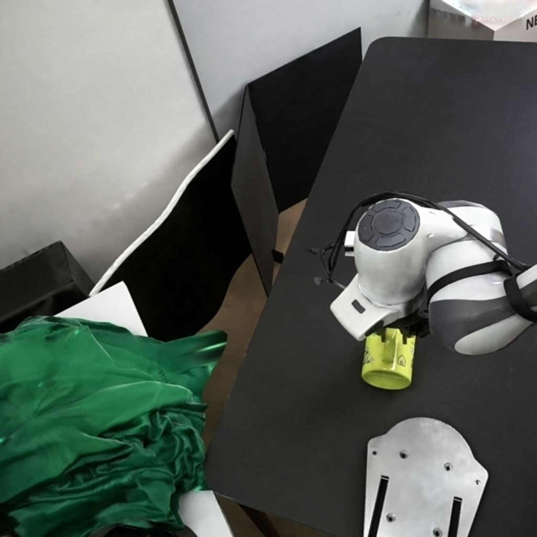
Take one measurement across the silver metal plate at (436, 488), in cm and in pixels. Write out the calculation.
Actual size ≈ 18.7 cm
Edges: (366, 477), (488, 477)
Size in the image = 488 − 366 = 122 px
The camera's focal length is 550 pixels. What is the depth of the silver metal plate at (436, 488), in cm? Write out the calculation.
Distance = focal length × actual size ÷ size in the image = 550 × 18.7 ÷ 122 = 84.3 cm
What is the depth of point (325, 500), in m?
0.904
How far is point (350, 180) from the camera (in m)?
1.294
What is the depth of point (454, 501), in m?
0.869
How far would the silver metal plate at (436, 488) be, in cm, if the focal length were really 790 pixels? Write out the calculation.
Distance = focal length × actual size ÷ size in the image = 790 × 18.7 ÷ 122 = 121.1 cm
